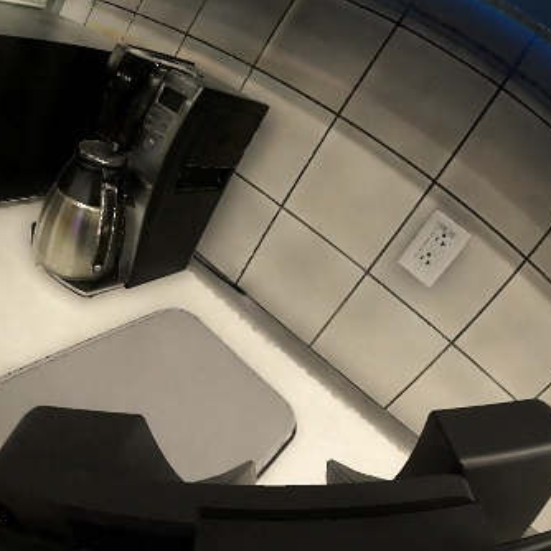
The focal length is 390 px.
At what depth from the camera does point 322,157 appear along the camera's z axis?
2.177 ft

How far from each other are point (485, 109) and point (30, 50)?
2.377 feet

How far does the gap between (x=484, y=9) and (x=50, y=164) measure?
2.458 feet

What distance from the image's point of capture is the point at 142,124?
49.7 centimetres

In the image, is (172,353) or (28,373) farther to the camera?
(172,353)

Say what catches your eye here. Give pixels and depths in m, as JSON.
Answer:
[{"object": "black coffee maker", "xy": [132, 96], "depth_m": 0.465}, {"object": "steel coffee carafe", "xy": [84, 228], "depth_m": 0.520}]

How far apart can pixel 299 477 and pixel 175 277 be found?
432 millimetres

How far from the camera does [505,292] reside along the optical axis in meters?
0.570

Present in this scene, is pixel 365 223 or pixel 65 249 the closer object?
pixel 65 249

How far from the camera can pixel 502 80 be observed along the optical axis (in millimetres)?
490

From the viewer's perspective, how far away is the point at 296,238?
0.725 m

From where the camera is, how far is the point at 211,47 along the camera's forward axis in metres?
0.703

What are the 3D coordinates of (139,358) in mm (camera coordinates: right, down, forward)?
(-191, 114, 506)

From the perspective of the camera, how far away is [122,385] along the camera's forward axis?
0.457 meters

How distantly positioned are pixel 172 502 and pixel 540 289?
0.680 meters

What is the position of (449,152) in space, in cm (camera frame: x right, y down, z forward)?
(28.1, -20.4, 56.3)

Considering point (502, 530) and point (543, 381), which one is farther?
point (543, 381)

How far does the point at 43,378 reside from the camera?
39.8 centimetres
